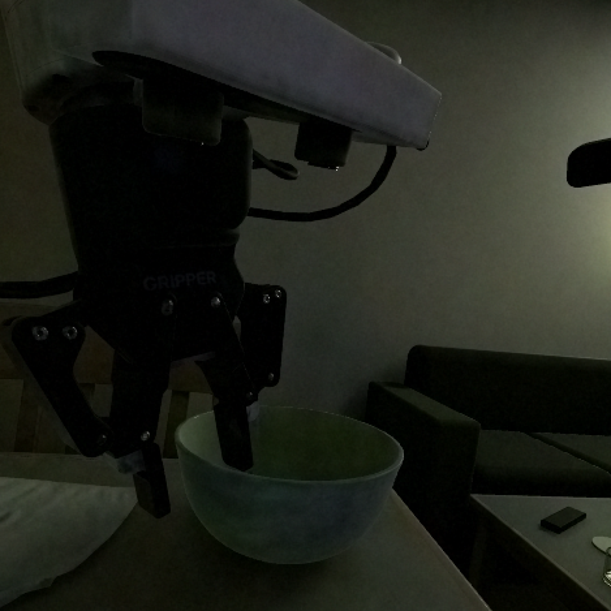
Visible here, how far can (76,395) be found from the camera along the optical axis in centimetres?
14.1

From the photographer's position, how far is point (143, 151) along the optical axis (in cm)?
14.8

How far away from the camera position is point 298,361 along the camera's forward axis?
74.10 inches

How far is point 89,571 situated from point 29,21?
0.254 meters

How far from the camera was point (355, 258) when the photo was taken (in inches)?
76.15

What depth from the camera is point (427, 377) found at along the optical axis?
1.768m

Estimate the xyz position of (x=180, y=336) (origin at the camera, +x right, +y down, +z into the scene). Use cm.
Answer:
(-5.9, 1.7, 18.0)

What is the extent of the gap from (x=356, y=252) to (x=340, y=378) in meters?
0.612

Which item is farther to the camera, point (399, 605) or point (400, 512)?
point (400, 512)

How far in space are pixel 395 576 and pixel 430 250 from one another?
1.901 m

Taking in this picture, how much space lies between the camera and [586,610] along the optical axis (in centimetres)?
69.8

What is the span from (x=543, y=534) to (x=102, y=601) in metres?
1.040

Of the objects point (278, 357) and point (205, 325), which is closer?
point (205, 325)

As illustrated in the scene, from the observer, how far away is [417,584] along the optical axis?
8.61 inches

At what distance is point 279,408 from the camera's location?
1.071ft

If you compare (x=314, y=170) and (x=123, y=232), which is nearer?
(x=123, y=232)

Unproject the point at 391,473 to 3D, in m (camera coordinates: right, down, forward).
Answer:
(0.048, 0.097, 0.210)
